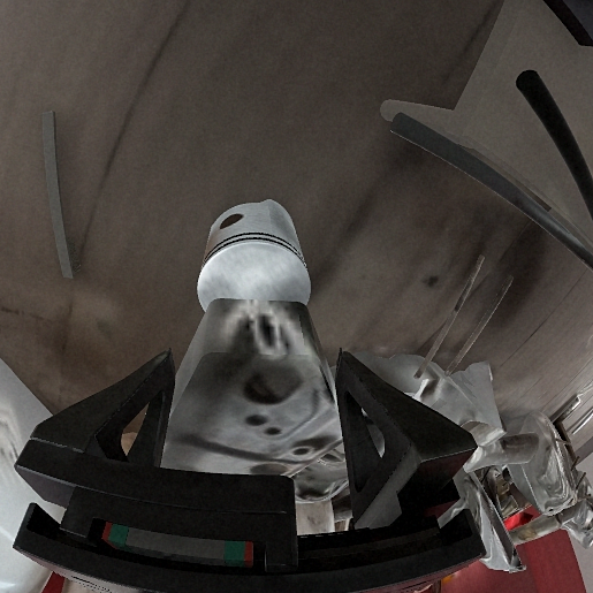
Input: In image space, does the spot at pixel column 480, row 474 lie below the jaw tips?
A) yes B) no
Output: A
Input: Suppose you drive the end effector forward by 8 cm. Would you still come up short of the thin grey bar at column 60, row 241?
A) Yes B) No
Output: A
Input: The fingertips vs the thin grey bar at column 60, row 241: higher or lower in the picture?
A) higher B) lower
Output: B
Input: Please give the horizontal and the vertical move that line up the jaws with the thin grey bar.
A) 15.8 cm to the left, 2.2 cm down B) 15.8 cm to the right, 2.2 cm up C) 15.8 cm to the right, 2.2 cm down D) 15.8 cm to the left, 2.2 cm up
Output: D
